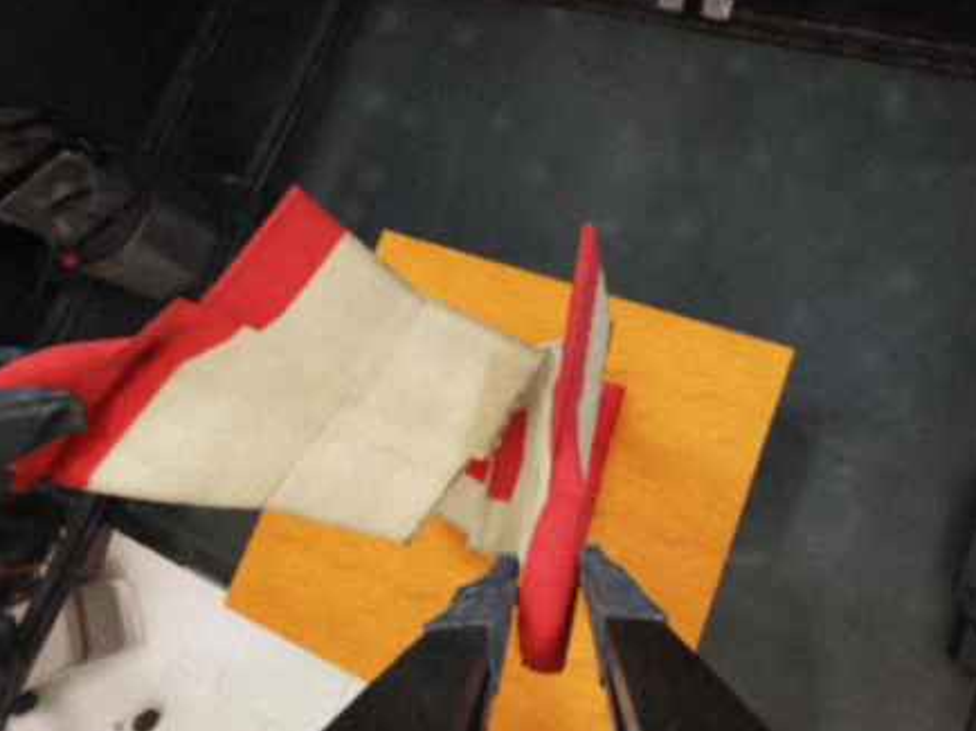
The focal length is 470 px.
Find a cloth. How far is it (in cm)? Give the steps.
Location: (385, 414)
Edges: (82, 341), (607, 457)
Apparent size = √((607 − 82)² + (457 − 341)²) = 538 px
Physical size ≈ 28.3 cm
Depth = focal length × physical size / apparent size = 470 × 28.3 / 538 = 24.7 cm
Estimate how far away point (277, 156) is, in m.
0.572
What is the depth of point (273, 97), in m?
0.594
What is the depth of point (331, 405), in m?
0.216
